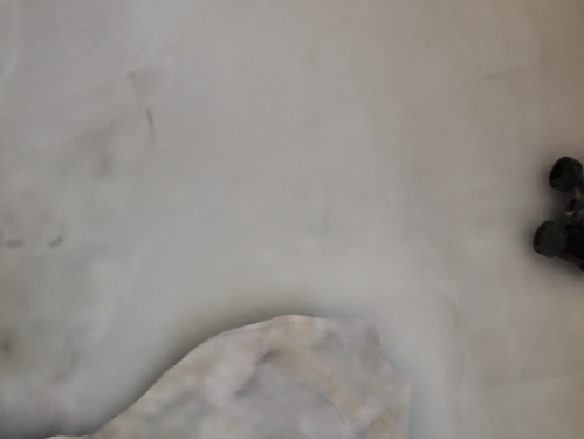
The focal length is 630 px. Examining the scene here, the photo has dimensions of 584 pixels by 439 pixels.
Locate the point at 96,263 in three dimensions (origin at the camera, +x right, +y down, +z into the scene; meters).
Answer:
(-0.064, 0.015, 0.207)

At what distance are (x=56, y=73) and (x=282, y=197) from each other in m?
0.089

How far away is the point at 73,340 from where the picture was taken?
0.202 meters

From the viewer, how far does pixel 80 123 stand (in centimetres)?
21.3

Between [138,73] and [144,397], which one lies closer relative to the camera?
[144,397]

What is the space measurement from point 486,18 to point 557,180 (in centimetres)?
7.0

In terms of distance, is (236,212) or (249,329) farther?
(236,212)

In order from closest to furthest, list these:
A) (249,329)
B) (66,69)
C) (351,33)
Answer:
1. (249,329)
2. (66,69)
3. (351,33)

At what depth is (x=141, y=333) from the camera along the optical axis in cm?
20.6

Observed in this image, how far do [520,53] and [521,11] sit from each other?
0.018 metres

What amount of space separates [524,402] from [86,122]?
181 mm

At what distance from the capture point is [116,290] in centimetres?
20.7

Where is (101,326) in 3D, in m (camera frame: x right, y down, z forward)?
(-0.062, 0.034, 0.204)

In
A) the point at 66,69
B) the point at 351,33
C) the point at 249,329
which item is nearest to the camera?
the point at 249,329

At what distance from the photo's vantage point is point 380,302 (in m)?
0.221

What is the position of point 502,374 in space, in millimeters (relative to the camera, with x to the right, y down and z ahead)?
(75, 55, 225)

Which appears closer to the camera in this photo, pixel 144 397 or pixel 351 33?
pixel 144 397

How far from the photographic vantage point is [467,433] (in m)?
0.219

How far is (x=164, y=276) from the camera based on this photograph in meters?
0.210

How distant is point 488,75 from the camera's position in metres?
0.243

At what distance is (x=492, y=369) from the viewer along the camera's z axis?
0.736 ft

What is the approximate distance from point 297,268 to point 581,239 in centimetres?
10.1

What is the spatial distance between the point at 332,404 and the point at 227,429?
33 mm
